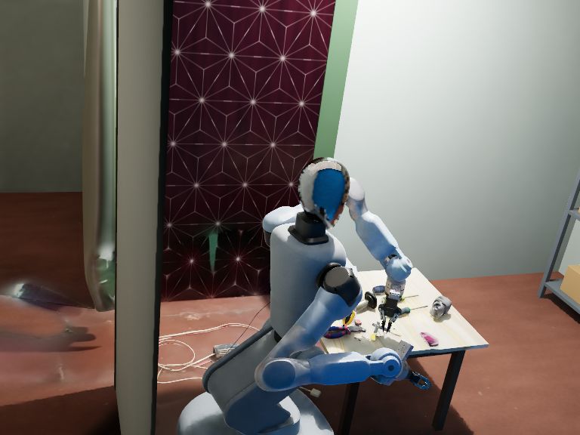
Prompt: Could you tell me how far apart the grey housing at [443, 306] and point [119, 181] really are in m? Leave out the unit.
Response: 1.44

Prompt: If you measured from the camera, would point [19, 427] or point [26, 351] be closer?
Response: point [19, 427]

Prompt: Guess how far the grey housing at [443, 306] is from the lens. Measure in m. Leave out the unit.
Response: 2.73

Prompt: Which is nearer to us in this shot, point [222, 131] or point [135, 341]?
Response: point [135, 341]

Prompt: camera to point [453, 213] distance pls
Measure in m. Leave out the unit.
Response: 3.90

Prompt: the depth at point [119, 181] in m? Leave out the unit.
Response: 2.30

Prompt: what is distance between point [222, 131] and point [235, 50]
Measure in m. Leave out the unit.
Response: 0.40

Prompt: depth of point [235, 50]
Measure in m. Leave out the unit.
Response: 3.01

